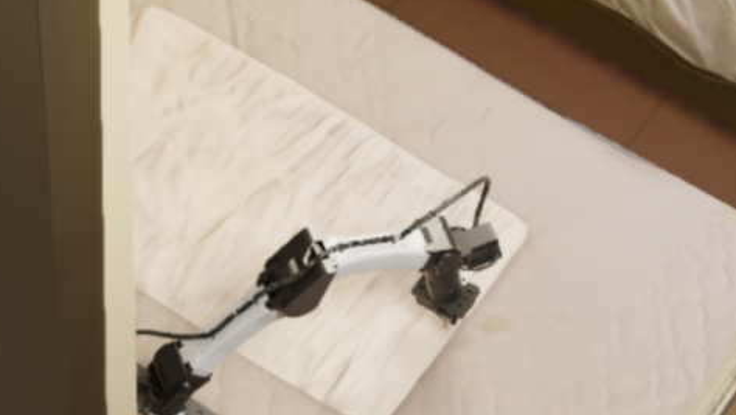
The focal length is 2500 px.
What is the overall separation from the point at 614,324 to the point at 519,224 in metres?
0.24

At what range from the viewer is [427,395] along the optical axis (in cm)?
423.8

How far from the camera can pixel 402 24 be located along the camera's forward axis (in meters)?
4.67

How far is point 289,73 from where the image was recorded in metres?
4.57

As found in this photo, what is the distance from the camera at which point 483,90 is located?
4580mm

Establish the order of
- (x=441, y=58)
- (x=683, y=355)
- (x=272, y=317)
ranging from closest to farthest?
(x=272, y=317), (x=683, y=355), (x=441, y=58)

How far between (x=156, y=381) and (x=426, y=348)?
471mm

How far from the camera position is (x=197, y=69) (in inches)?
178.55

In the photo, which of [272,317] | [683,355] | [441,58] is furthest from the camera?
[441,58]

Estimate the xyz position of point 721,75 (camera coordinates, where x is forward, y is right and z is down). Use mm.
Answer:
(4924, 692, -258)

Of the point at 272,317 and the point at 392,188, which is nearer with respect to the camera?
the point at 272,317

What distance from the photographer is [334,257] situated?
155.14 inches

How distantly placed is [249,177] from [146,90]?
0.26 meters

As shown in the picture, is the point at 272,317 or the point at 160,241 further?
the point at 160,241

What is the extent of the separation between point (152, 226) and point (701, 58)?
1.22 meters

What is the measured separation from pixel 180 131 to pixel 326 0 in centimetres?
40.9

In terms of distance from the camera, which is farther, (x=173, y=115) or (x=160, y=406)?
(x=173, y=115)

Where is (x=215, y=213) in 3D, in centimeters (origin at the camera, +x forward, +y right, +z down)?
(438.3, -26.8, 1.1)

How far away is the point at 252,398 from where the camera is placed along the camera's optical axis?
421.3 cm

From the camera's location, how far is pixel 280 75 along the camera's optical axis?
4.56 m

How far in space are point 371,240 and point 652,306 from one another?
637mm

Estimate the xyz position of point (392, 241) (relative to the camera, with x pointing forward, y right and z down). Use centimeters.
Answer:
(399.9, 3.8, 5.5)

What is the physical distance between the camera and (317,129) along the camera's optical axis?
4.48 meters
